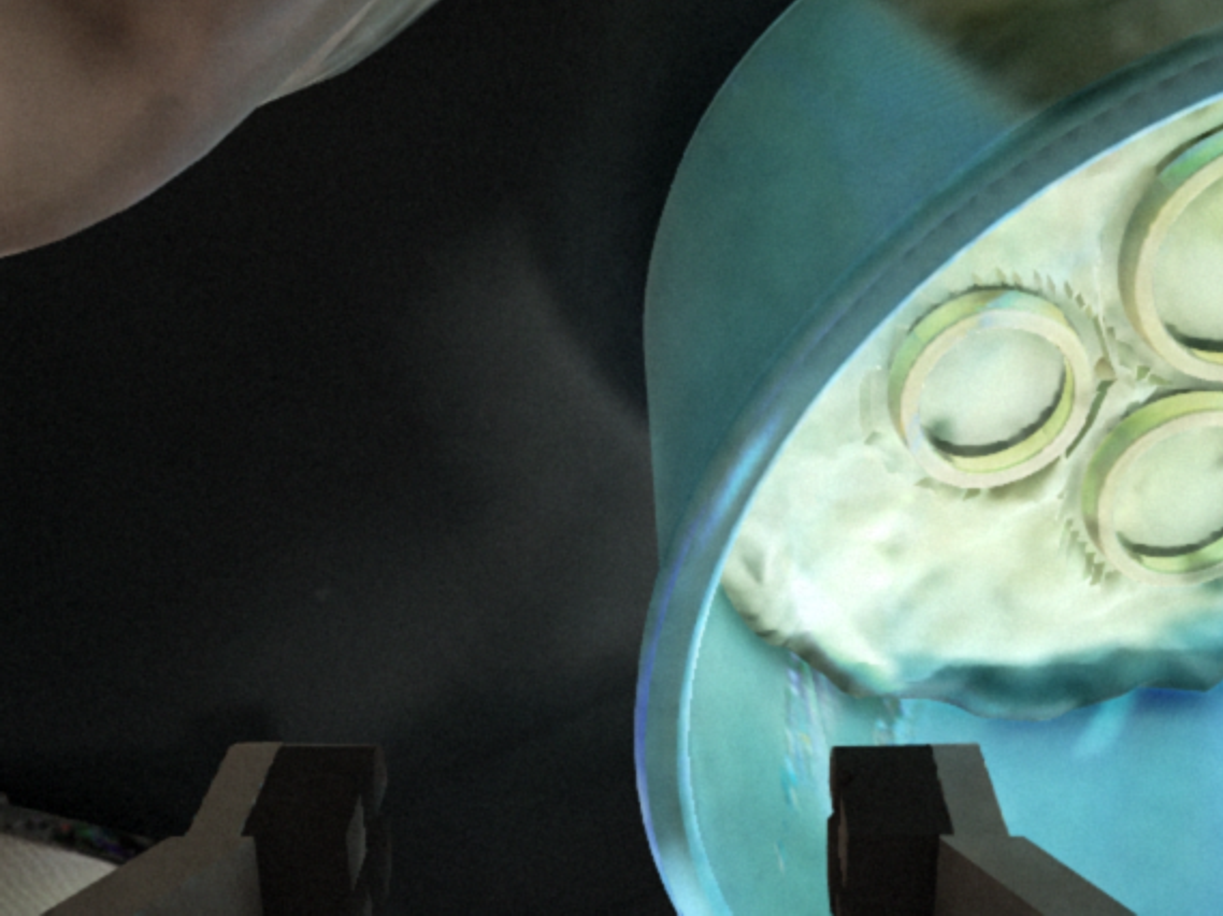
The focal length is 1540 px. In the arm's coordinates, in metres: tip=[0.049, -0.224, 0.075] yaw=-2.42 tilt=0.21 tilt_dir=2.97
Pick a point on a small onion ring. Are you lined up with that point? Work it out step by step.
Small onion ring: pixel (916, 370)
Where the gripper would land: (543, 275)
Gap right in the picture ~ 0.054 m
Gap up in the picture ~ 0.002 m
Picture right, in the arm's axes = (cos(yaw), sin(yaw)) = (cos(-2.42), sin(-2.42)) = (-0.751, -0.661)
Picture up, in the arm's axes = (-sin(yaw), cos(yaw)) = (0.661, -0.751)
Move = gap right * picture right + gap up * picture up = 0.054 * (-0.751, -0.661) + 0.002 * (0.661, -0.751) = (-0.039, -0.037) m
New position = tip + move = (0.049, -0.224) + (-0.039, -0.037) = (0.010, -0.261) m
Length of the move = sqrt((-0.039)**2 + (-0.037)**2) = 0.054 m
Lined up (within 0.02 m)? 0.054 >= 0.02, so no
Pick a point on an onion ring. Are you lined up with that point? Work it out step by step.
Onion ring: pixel (1114, 446)
Where the gripper would land: (543, 275)
Gap right in the picture ~ 0.088 m
Gap up in the picture ~ -0.016 m
Picture right, in the arm's axes = (cos(yaw), sin(yaw)) = (cos(-2.42), sin(-2.42)) = (-0.751, -0.661)
Picture up, in the arm's axes = (-sin(yaw), cos(yaw)) = (0.661, -0.751)
Move = gap right * picture right + gap up * picture up = 0.088 * (-0.751, -0.661) + (-0.016) * (0.661, -0.751) = (-0.077, -0.046) m
New position = tip + move = (0.049, -0.224) + (-0.077, -0.046) = (-0.028, -0.270) m
Length of the move = sqrt((-0.077)**2 + (-0.046)**2) = 0.090 m
Lined up (within 0.02 m)? 0.090 >= 0.02, so no
